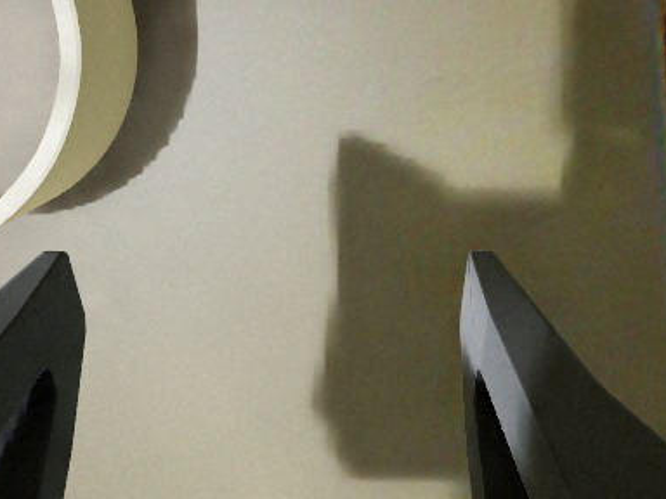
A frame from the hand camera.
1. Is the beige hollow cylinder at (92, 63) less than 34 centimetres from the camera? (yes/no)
Yes.
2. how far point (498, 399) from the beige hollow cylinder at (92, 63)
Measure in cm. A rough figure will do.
12 centimetres.
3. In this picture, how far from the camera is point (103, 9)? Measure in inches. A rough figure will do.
8 inches.
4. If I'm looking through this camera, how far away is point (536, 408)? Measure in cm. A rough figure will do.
8 centimetres.
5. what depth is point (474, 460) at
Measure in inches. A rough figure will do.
5 inches.
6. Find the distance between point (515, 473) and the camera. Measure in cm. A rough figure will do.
11 centimetres.
